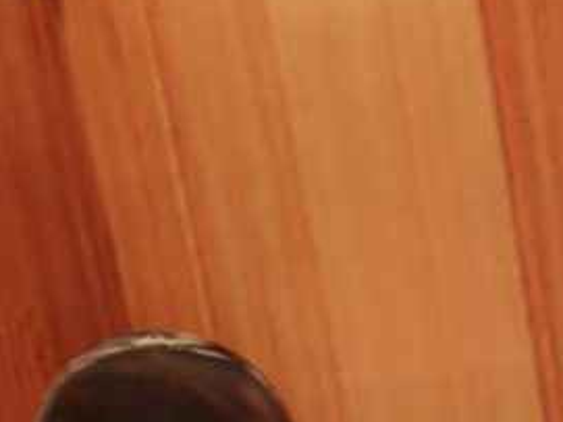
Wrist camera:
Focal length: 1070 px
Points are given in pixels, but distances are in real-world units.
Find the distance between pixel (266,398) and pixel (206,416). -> 9 millimeters
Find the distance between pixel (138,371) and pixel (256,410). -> 15 millimeters
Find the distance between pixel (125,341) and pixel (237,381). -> 14 millimeters
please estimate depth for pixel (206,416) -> 126 millimeters
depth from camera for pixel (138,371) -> 120 millimeters
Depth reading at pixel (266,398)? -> 122 millimeters
